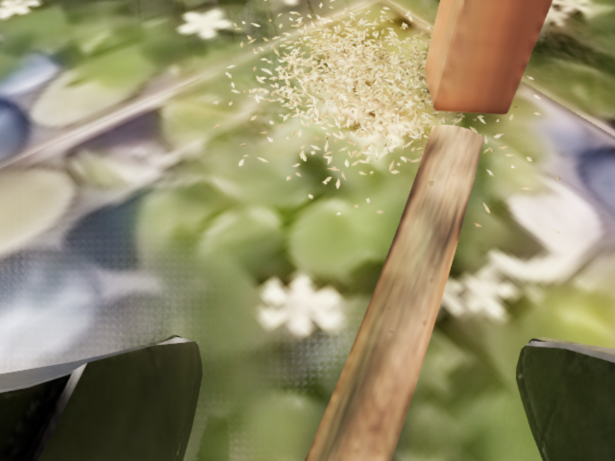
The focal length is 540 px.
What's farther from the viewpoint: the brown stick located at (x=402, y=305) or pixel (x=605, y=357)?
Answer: brown stick located at (x=402, y=305)
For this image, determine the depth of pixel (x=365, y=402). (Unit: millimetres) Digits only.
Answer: 130
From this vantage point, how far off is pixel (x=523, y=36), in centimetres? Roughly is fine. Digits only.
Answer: 18
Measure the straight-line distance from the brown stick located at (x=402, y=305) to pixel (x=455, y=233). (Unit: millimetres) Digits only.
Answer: 31
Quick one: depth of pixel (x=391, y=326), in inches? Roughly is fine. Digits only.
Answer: 6
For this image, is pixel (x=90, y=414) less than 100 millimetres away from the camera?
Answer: Yes.
